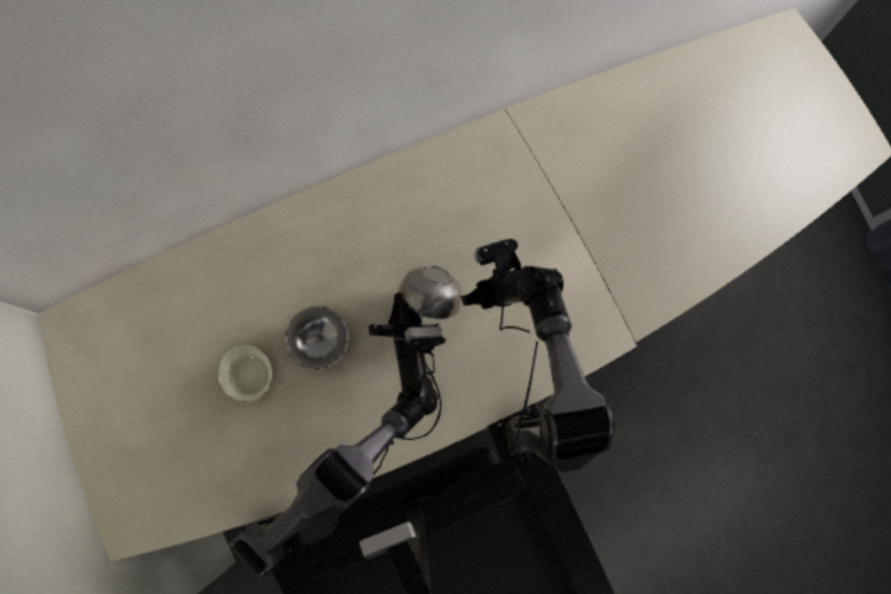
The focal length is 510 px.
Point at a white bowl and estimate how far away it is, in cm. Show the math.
Pixel: (239, 382)
Opposite edges: (244, 345), (244, 402)
Span in pixels = 402 - 345 = 57 px
True span: about 12.7 cm
Depth = focal length * true span / span in pixels = 510 * 12.7 / 57 = 113.6 cm
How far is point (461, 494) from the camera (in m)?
1.005
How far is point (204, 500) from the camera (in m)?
1.029
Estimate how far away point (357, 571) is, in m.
0.973
